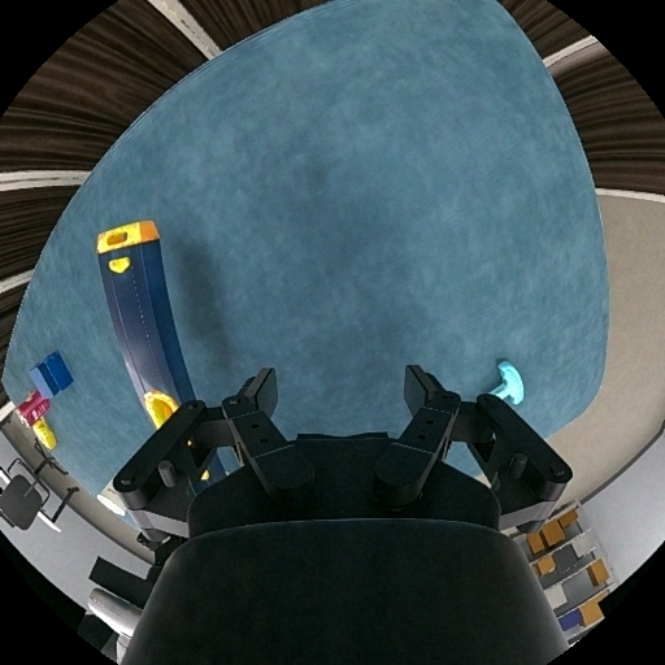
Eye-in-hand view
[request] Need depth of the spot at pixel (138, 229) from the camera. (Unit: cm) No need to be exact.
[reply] 14 centimetres
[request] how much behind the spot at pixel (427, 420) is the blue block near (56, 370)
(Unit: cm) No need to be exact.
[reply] 20 centimetres
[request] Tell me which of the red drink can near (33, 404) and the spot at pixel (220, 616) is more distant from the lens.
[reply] the red drink can near (33, 404)
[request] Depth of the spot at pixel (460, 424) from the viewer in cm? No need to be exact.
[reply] 10 centimetres
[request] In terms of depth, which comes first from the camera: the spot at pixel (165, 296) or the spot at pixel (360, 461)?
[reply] the spot at pixel (360, 461)
